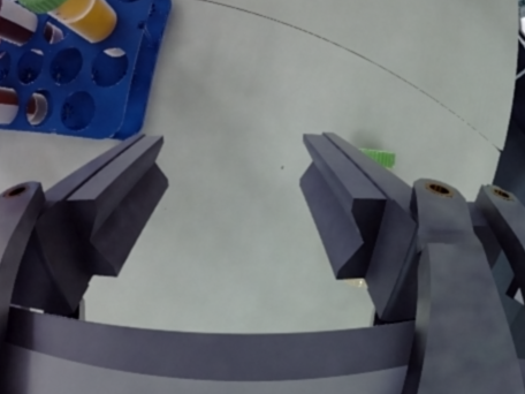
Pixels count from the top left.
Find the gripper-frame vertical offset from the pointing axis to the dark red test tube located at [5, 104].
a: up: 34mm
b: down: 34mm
a
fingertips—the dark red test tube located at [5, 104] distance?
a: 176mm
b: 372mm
a
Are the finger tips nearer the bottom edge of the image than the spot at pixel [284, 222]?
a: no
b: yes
a
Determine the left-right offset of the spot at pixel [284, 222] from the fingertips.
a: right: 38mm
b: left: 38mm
a
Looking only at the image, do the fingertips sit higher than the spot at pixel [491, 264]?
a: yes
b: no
a
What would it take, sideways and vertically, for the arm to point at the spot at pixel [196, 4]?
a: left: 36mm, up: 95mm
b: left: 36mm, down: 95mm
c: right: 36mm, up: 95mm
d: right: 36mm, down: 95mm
a
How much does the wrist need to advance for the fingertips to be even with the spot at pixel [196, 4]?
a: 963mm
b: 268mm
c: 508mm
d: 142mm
d
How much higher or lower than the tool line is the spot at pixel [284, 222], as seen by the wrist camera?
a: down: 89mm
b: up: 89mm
a
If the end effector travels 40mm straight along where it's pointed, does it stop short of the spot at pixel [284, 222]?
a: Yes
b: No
a
